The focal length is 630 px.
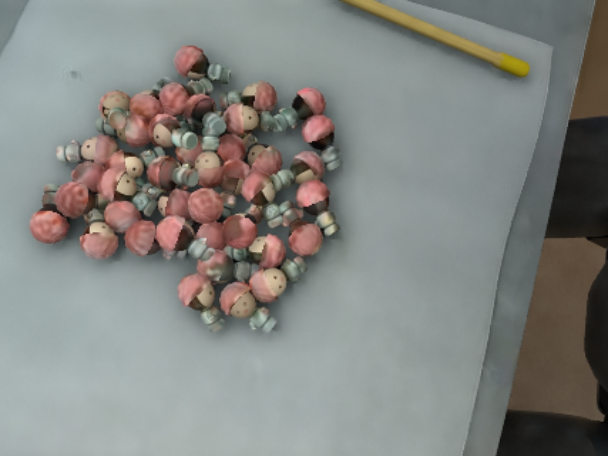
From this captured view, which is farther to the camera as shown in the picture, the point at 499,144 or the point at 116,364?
the point at 499,144

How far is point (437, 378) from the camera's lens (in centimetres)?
34.1

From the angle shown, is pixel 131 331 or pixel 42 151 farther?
pixel 42 151

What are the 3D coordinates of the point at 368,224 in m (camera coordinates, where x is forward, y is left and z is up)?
(0.362, -0.037, 0.002)

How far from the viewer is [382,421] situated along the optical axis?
0.334 metres

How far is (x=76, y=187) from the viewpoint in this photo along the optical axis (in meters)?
0.331

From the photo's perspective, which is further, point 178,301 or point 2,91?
point 2,91

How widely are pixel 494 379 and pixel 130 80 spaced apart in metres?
0.273

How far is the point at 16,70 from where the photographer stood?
0.373m

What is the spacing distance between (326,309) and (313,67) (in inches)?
5.88

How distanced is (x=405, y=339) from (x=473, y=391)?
46mm

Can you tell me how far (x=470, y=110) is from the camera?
38.5 cm

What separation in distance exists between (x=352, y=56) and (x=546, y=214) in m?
0.153

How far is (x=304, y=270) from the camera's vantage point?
1.127 ft

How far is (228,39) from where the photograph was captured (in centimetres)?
38.7

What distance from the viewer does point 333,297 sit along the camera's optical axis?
349 millimetres

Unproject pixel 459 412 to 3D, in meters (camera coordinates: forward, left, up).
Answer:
(0.337, -0.084, -0.100)
